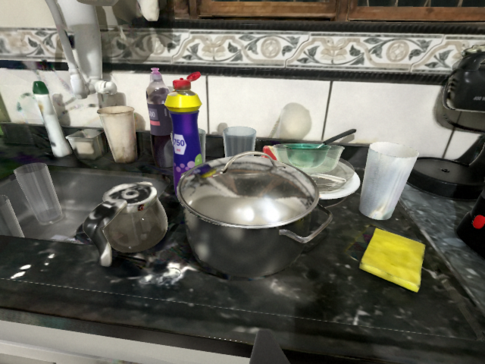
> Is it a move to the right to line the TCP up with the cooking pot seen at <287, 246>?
Yep.
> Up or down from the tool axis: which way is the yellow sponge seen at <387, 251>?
down
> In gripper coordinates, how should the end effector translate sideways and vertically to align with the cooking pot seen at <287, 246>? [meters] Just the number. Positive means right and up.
(0.058, -0.097)
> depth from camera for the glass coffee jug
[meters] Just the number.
0.423
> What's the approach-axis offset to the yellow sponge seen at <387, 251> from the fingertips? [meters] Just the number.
0.317
